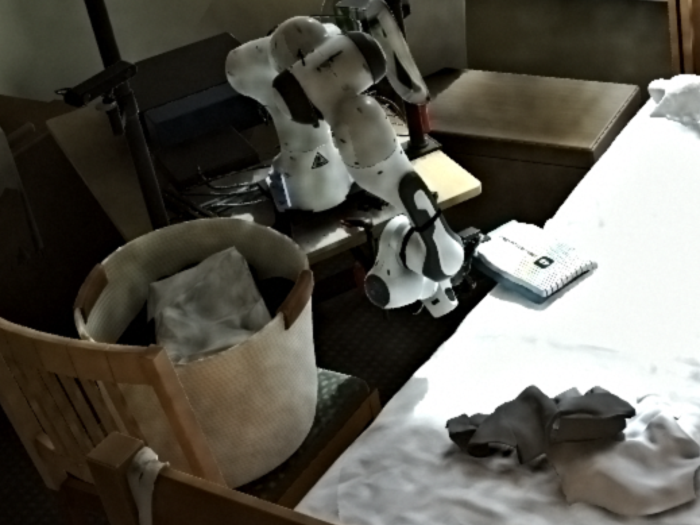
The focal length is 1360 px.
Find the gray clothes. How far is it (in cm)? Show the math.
Pixel: (595, 416)
Edge pixels: (459, 446), (616, 395)
Size in the image = √((616 − 459)² + (446 − 395)²) = 165 px
Actual size ≈ 29.4 cm
Distance = focal length × actual size / size in the image = 1360 × 29.4 / 165 = 242.3 cm
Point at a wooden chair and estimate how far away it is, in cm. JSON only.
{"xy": [47, 452], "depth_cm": 247.0}
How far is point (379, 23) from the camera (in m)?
2.994
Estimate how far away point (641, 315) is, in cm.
272.7
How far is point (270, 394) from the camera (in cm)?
235.6
